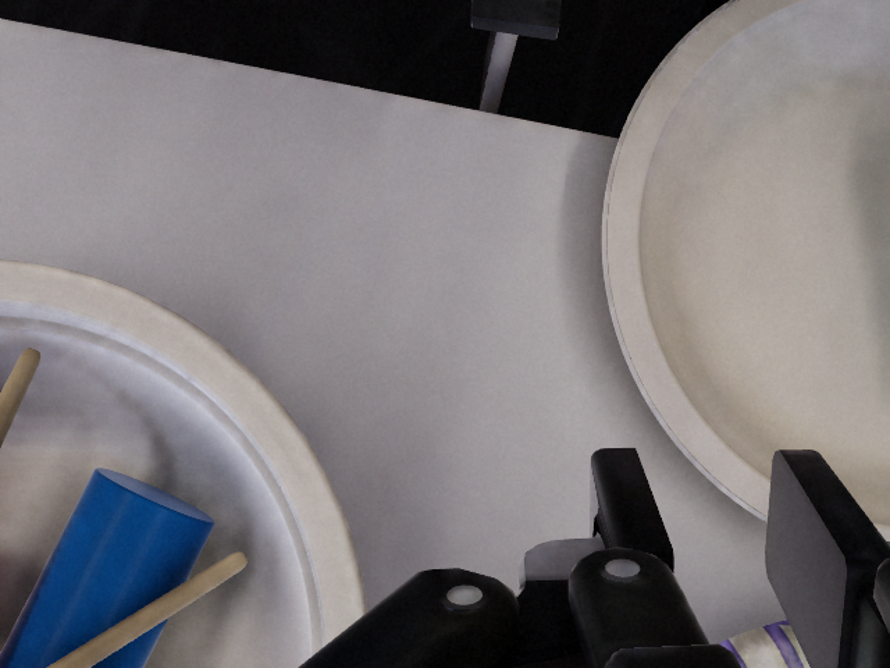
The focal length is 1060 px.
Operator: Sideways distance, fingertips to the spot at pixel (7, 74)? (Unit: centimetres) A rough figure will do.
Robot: 16 cm left, more or less.
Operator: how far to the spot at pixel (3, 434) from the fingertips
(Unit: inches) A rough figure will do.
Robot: 5 in.
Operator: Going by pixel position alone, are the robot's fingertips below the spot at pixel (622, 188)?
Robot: Yes.
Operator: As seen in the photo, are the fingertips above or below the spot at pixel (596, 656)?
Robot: The fingertips appear above the spot at pixel (596, 656) in the photo.
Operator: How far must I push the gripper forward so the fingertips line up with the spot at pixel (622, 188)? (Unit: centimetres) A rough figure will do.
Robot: Approx. 10 cm.
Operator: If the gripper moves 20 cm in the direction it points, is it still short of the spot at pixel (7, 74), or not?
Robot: no
